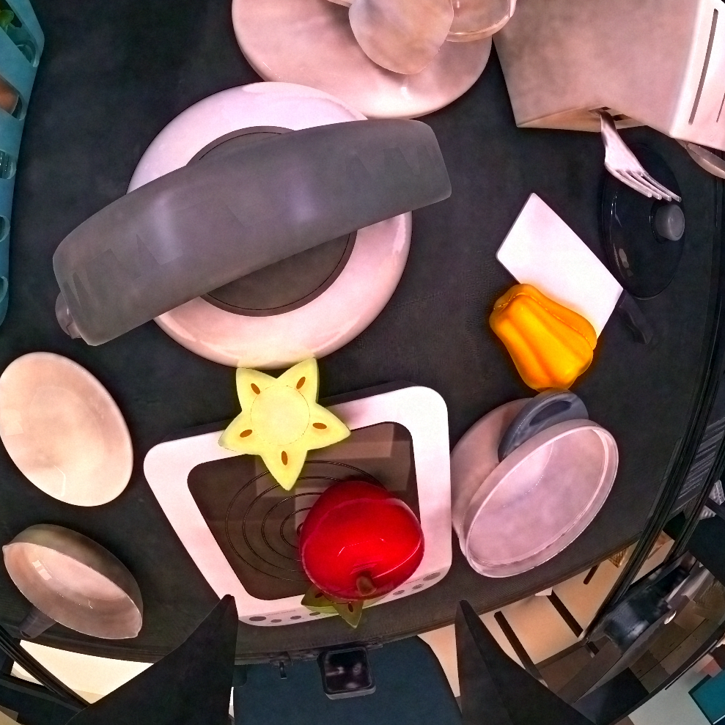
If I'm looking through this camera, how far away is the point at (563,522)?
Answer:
225 mm
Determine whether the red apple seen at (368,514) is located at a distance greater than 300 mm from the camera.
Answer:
nope
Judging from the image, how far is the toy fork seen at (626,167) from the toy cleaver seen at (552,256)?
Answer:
85 mm
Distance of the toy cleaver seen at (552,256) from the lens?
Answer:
196 mm
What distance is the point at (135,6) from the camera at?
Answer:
102 mm
